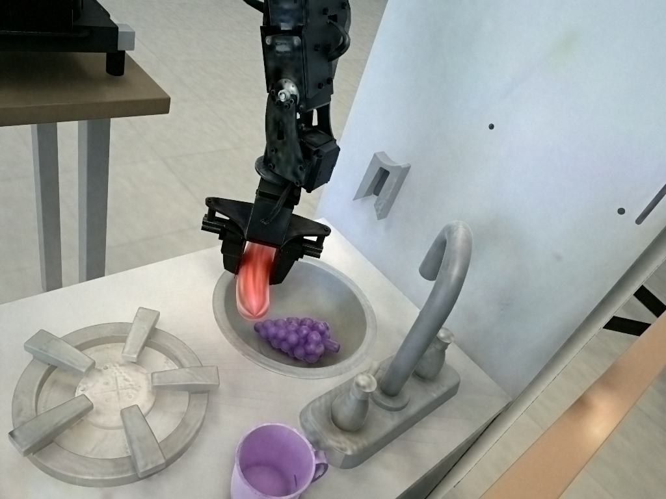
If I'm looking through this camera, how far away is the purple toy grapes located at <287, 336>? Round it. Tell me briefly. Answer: I'd estimate 51cm.
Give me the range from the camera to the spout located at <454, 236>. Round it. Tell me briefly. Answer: The spout located at <454, 236> sits about 38cm away.
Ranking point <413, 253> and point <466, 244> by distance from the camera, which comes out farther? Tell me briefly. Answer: Farther: point <413, 253>
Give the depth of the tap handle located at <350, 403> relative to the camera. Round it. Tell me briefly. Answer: I'd estimate 39cm.
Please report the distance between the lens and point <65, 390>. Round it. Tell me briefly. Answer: Roughly 37cm from the viewpoint.
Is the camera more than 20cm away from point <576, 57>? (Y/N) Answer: Y
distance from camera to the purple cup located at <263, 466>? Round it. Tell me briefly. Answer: It's 37cm away.
